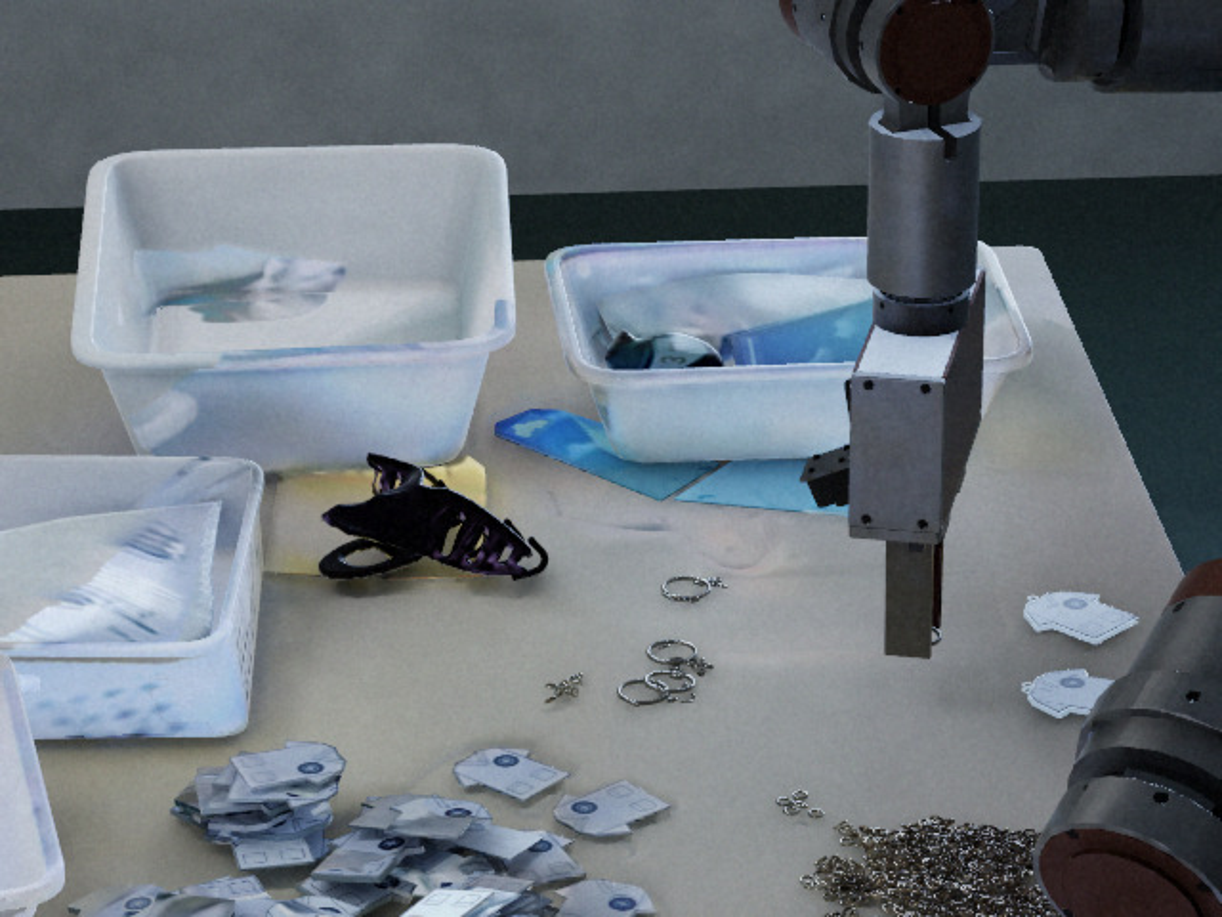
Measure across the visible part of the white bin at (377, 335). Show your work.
Actual size ~ 24.2 cm
Edges: (72, 314), (515, 305)
Size in the image = sqrt((515 - 72)**2 + (314 - 305)**2) = 443 px
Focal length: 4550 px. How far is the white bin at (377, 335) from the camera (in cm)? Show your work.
Depth = focal length * actual size / size in the image = 4550 * 24.2 / 443 = 248.6 cm
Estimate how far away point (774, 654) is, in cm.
229.1
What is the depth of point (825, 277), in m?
2.628
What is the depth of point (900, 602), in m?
2.206
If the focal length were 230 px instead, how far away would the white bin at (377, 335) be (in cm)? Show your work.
Depth = focal length * actual size / size in the image = 230 * 24.2 / 443 = 12.6 cm
